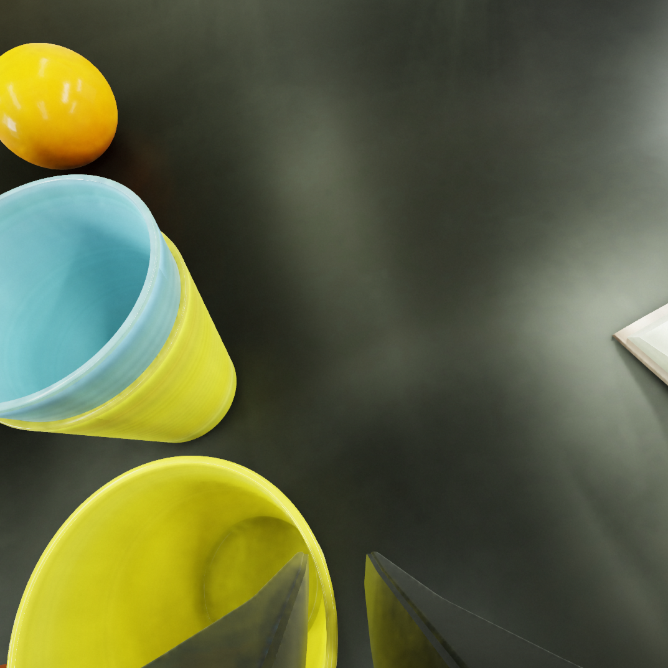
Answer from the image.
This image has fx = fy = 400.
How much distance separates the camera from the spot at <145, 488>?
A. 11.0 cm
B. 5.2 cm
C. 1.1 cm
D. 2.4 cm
A. 11.0 cm
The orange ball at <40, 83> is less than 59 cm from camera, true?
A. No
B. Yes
B. Yes
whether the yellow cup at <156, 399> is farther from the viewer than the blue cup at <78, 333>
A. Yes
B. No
B. No
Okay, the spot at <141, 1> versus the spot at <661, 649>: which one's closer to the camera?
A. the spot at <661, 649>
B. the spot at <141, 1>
A. the spot at <661, 649>
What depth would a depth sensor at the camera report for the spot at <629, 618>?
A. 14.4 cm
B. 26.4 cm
A. 14.4 cm
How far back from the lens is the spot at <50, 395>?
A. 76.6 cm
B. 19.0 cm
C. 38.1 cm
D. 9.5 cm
D. 9.5 cm
